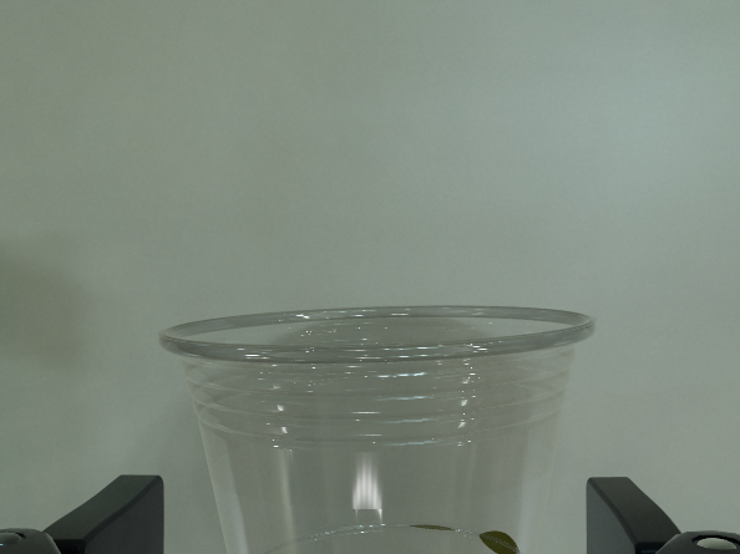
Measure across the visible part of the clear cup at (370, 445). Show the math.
Physical size ≈ 7.0 cm
Edge pixels: (203, 445), (556, 445)
Size in the image = 556 - 203 = 353 px
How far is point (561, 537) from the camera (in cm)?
22.5
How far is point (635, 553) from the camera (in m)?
0.111
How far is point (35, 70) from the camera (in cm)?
26.5
